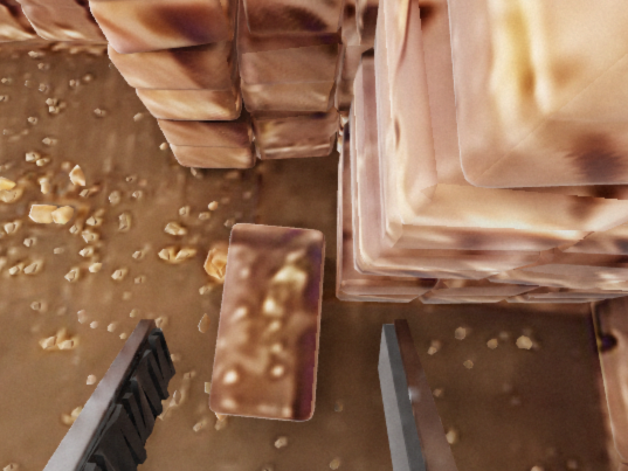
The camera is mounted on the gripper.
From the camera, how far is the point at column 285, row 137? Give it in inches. 5.5 in
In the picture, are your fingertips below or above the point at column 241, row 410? above
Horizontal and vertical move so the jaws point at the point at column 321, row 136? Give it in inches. 0.5 in to the right, 1.8 in up
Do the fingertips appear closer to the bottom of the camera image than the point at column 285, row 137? yes
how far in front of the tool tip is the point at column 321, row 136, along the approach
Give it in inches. 2.3 in
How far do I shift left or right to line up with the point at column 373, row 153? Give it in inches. 1.0 in to the right
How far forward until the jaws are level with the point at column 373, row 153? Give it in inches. 0.2 in
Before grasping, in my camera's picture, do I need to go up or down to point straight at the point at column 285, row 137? up
